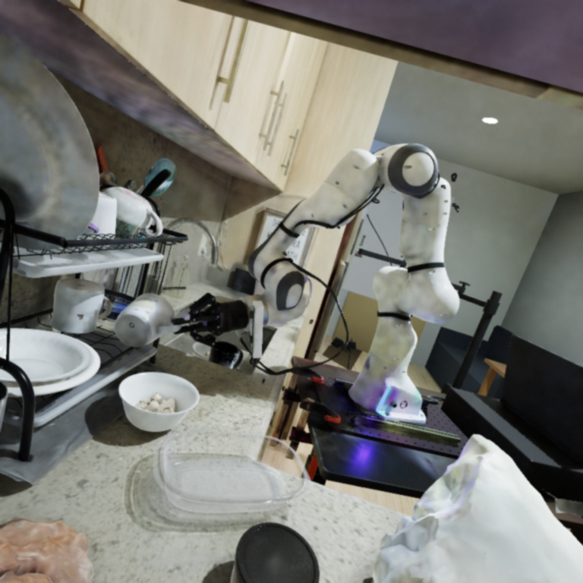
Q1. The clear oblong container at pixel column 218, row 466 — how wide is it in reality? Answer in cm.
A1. approximately 14.1 centimeters

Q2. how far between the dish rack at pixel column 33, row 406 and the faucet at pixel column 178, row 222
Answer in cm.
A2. approximately 82.1 centimeters

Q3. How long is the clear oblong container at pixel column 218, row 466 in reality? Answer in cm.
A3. approximately 25.0 centimeters

